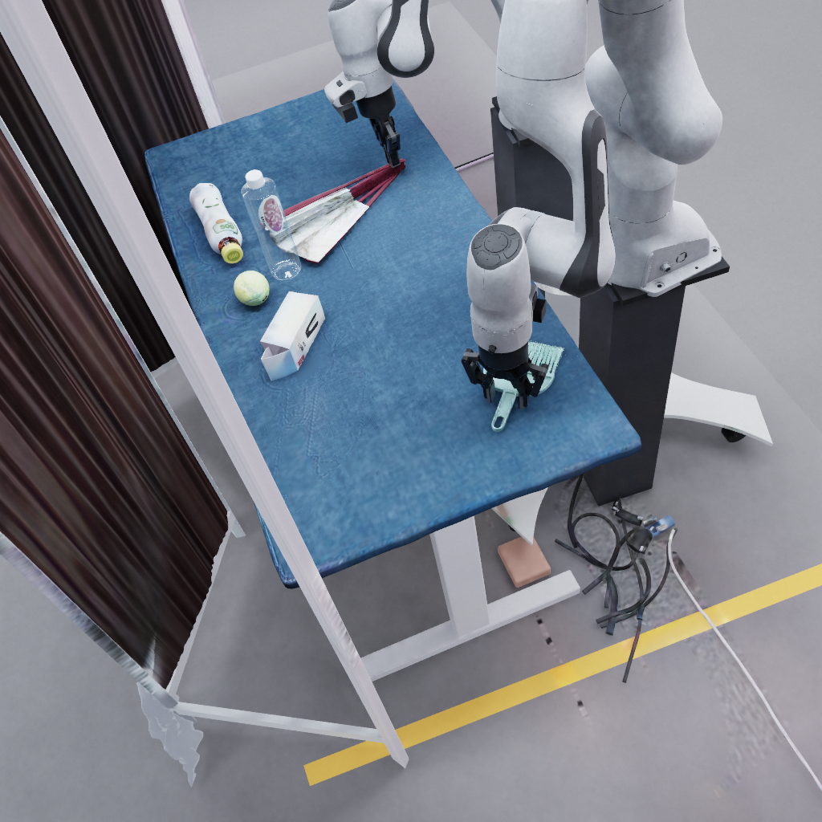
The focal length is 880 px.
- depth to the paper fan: 6 ft.
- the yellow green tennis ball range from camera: 5 ft.
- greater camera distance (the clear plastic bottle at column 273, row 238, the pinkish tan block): The pinkish tan block.
